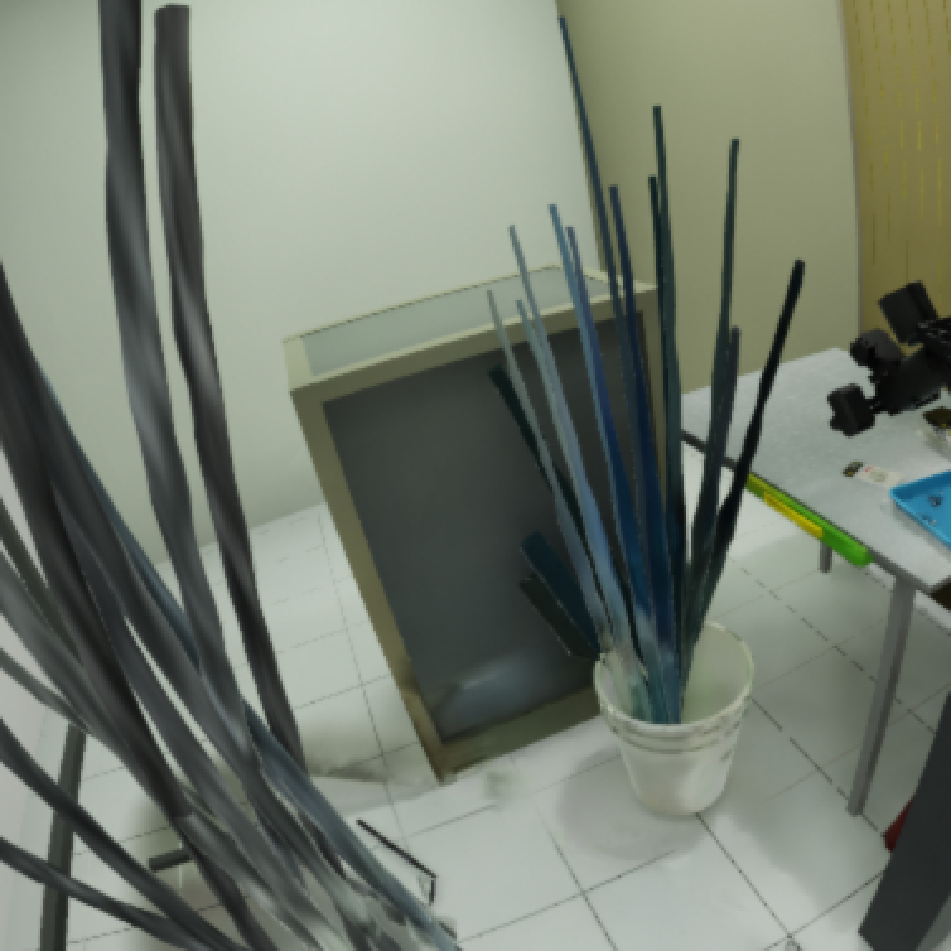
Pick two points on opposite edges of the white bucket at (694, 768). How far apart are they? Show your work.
True size ≈ 28.7 cm
Edges: (618, 742), (751, 700)
Size in the image = √((751 - 618)² + (742 - 700)²) = 139 px
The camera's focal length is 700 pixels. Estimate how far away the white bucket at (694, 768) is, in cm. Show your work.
Distance from the camera = focal length × true size / size in the image = 700 × 28.7 / 139 = 144.5 cm
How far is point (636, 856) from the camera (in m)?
1.469
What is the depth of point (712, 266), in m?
2.461
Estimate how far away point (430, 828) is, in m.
1.626
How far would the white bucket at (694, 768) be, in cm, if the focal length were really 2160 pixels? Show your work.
Distance from the camera = focal length × true size / size in the image = 2160 × 28.7 / 139 = 446.0 cm
